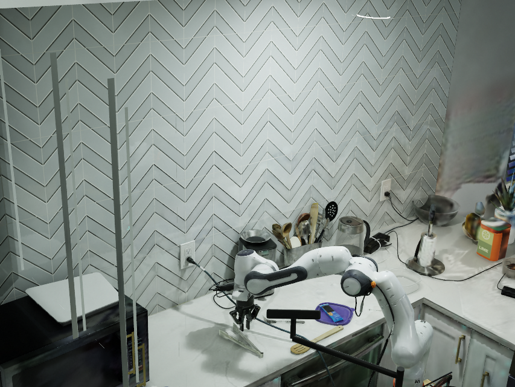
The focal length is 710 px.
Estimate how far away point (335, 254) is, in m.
2.680
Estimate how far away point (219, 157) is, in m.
3.095
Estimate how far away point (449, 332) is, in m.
3.360
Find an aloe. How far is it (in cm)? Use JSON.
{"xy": [505, 200], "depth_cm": 395.4}
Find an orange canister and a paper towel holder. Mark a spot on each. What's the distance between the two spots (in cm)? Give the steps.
Orange canister: pixel (493, 237), depth ≈ 373.1 cm
Paper towel holder: pixel (437, 268), depth ≈ 364.3 cm
Gap across the image ≈ 34.6 cm
Depth gap = 373.1 - 364.3 = 8.8 cm
Total distance = sqrt(gap across the image^2 + depth gap^2) = sqrt(34.6^2 + 8.8^2) = 35.7 cm
